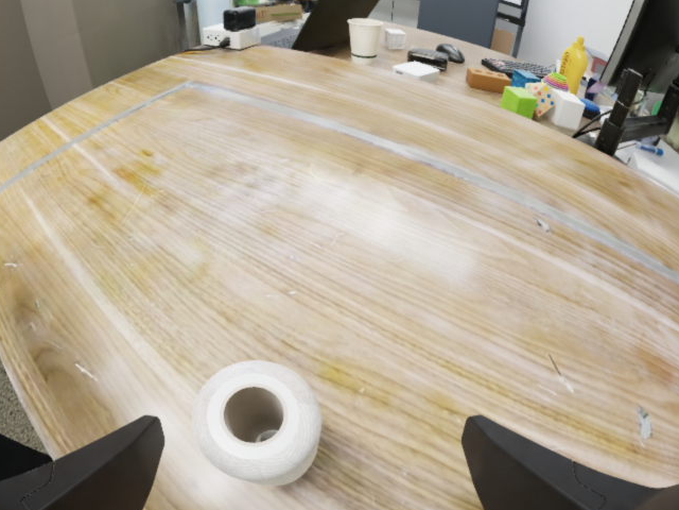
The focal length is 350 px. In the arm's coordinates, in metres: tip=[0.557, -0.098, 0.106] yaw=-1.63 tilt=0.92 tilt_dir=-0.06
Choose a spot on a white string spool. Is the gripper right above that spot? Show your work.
White string spool: pixel (262, 403)
Going straight down, the gripper lands at: (311, 478)
Gap right in the image ≈ -0.022 m
Gap up in the image ≈ 0.028 m
Image right, in the arm's axes = (cos(yaw), sin(yaw)) = (cos(-1.63), sin(-1.63)) = (-0.059, -0.998)
Image up, in the arm's axes = (-sin(yaw), cos(yaw)) = (0.998, -0.059)
Move = gap right × image right + gap up × image up = -0.022 × (-0.059, -0.998) + 0.028 × (0.998, -0.059) = (0.029, 0.020) m
Goal = tip + move = (0.557, -0.098) + (0.029, 0.020) = (0.586, -0.078) m
Distance to move = √(0.029² + 0.020²) = 0.035 m
Lined up (within 0.02 m)? 0.035 ≥ 0.02, so no
